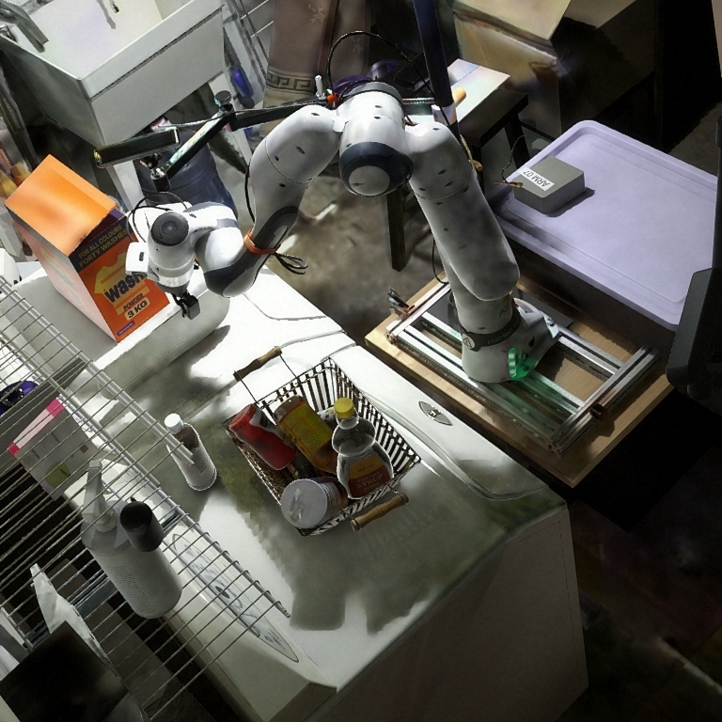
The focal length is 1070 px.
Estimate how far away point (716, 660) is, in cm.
259.2
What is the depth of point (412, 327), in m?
2.396
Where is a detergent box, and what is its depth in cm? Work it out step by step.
Location: (91, 273)
Edge pixels: (30, 174), (144, 322)
Size in the image = sqrt((144 - 30)^2 + (322 - 174)^2) = 187 px
Physical size ≈ 40.7 cm
Distance from the camera = focal length * physical size / size in the image = 1070 * 40.7 / 187 = 232.9 cm
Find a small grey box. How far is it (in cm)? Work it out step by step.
Location: (550, 183)
Edge pixels: (519, 201), (574, 166)
Size in the image = sqrt((574 - 519)^2 + (201 - 166)^2) = 65 px
Physical size ≈ 14.0 cm
Distance from the camera = focal length * physical size / size in the image = 1070 * 14.0 / 65 = 230.5 cm
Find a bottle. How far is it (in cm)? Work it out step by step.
Location: (355, 452)
Edge pixels: (337, 461), (377, 442)
Size in the image = sqrt((377 - 337)^2 + (461 - 442)^2) = 44 px
Physical size ≈ 8.0 cm
Distance from the camera = focal length * physical size / size in the image = 1070 * 8.0 / 44 = 194.5 cm
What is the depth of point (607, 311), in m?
2.269
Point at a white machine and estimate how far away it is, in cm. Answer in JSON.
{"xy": [496, 473], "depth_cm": 202.9}
